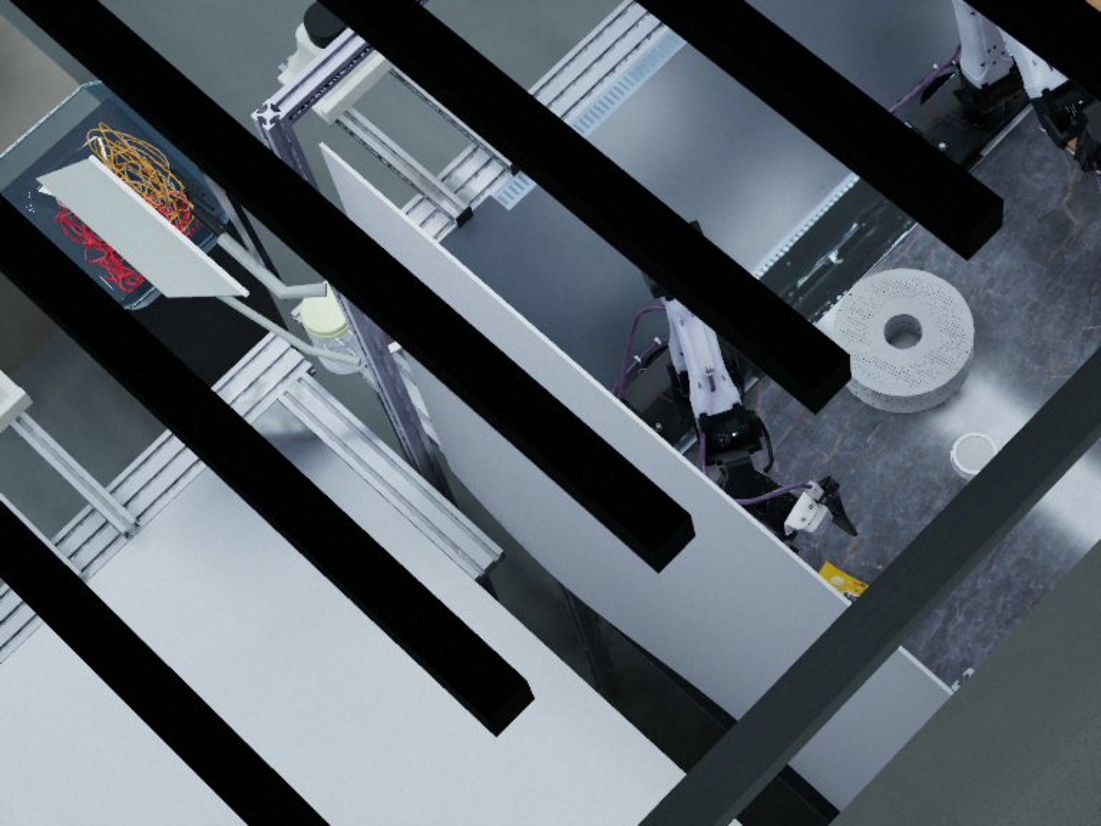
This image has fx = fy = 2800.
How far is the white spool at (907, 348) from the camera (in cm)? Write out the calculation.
True size ≈ 20.9 cm
Edge pixels: (886, 271), (925, 410)
Size in pixels = sqrt((925 - 886)^2 + (410 - 271)^2) = 144 px
Distance = focal length * true size / size in pixels = 2800 * 20.9 / 144 = 406.4 cm
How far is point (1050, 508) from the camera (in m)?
3.944
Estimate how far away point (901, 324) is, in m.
4.049
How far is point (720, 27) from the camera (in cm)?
196.7
